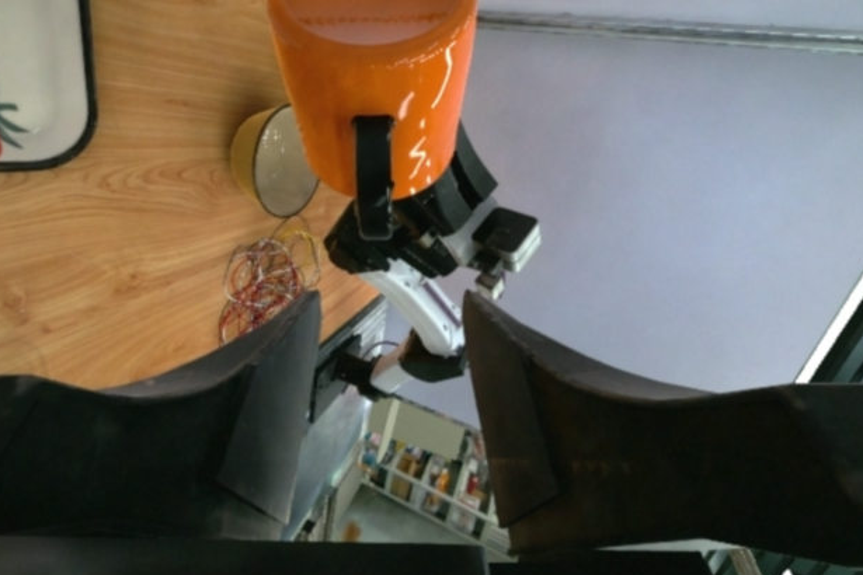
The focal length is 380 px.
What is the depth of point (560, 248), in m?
0.925
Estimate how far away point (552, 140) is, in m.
0.872
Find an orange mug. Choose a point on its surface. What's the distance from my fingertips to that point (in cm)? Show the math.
Where the fingertips would meet: pixel (391, 288), depth ~ 14.2 cm
Orange mug: pixel (375, 66), depth ~ 13.4 cm
Ahead = object depth - fingertip depth = 13.4 - 14.2 = -0.8 cm
Right of the fingertips ~ -0.6 cm
Down from the fingertips ~ -7.7 cm
Distance = sqrt(ahead**2 + right**2 + down**2) = sqrt((-0.8)**2 + (-0.6)**2 + (-7.7)**2) = 7.8 cm
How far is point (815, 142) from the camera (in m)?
0.703
